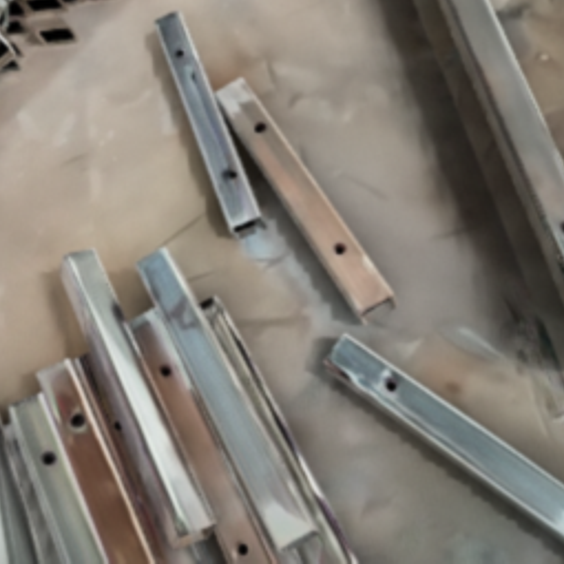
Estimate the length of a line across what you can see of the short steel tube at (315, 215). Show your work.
True span ≈ 12.8 cm
Edge pixels: (228, 84), (382, 315)
Span in pixels = sqrt((382 - 228)^2 + (315 - 84)^2) = 278 px
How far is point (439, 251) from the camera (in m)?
0.342
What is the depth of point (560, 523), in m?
0.276
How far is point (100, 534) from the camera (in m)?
0.303
